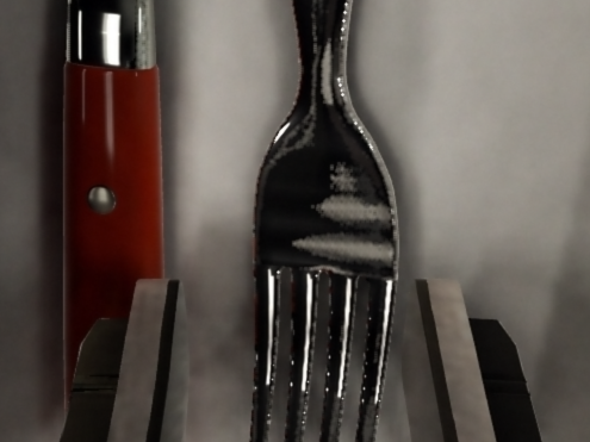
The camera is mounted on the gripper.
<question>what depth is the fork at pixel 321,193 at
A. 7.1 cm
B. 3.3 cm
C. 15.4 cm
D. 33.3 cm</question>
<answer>C</answer>
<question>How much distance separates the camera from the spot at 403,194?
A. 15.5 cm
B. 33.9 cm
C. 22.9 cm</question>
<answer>A</answer>
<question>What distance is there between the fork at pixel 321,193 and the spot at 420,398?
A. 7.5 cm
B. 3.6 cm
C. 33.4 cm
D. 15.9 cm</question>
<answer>B</answer>
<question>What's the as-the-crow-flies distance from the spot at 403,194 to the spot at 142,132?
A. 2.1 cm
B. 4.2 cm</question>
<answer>B</answer>
